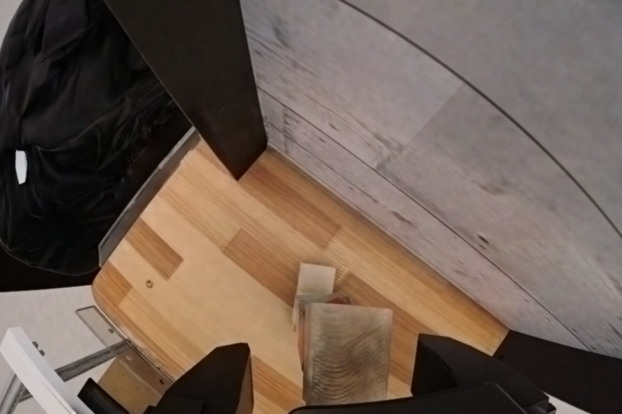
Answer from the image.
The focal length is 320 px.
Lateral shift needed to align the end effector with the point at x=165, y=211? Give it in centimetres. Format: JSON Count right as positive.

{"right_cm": -14.3}

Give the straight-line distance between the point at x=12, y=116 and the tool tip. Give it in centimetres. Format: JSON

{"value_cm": 44.8}

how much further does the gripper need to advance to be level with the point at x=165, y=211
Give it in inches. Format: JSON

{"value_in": 8.0}

